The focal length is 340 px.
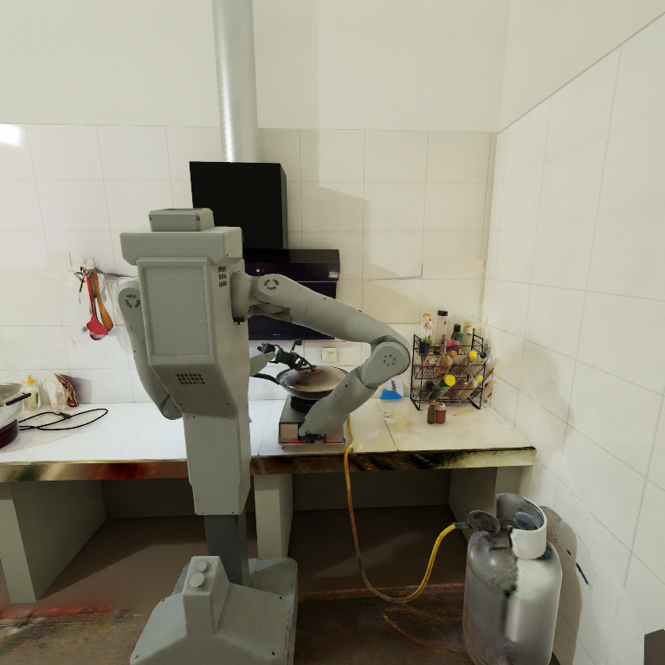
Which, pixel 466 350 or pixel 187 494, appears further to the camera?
pixel 187 494

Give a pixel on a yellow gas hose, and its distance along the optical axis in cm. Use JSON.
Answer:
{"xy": [419, 590], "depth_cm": 137.8}

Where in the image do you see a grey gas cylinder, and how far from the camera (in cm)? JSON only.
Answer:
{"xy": [507, 621], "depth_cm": 120.7}

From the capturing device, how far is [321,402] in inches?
45.82

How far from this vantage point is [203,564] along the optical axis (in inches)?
41.48

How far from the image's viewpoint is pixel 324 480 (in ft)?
7.080

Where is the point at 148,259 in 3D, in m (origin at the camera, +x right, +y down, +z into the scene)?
(-0.460, -0.183, 0.860)

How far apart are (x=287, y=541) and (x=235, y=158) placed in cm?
194.8

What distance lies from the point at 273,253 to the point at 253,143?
1.636ft

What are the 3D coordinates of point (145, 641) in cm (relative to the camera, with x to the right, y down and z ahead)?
(-60.1, 99.5, 110.9)

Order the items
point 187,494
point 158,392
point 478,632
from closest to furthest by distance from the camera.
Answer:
1. point 158,392
2. point 478,632
3. point 187,494

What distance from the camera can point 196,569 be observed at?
41.44 inches

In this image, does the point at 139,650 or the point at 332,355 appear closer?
the point at 139,650

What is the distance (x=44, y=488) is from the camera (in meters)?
1.667

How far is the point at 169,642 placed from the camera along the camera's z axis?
104.4 centimetres

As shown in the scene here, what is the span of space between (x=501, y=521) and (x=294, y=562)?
902 mm

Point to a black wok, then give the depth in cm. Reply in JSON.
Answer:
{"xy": [321, 395], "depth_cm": 152.9}

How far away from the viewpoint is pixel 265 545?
63.73 inches

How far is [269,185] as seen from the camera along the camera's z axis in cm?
154.6

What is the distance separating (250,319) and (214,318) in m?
0.956
